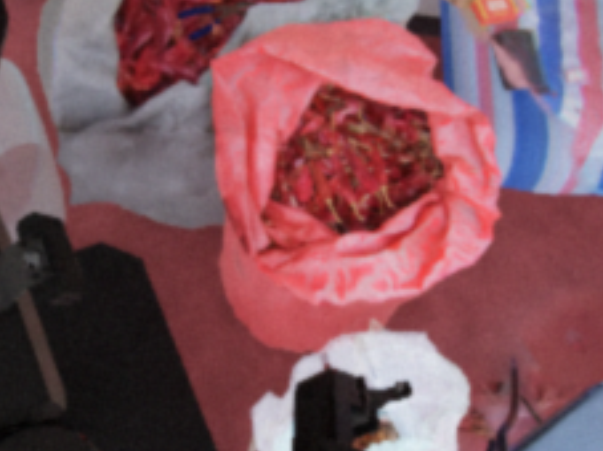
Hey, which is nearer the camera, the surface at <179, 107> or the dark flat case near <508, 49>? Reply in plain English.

It's the surface at <179, 107>.

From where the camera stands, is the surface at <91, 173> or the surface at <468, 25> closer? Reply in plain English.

The surface at <91, 173> is nearer.

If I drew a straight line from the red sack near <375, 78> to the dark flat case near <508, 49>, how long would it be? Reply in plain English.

About 1.7ft.

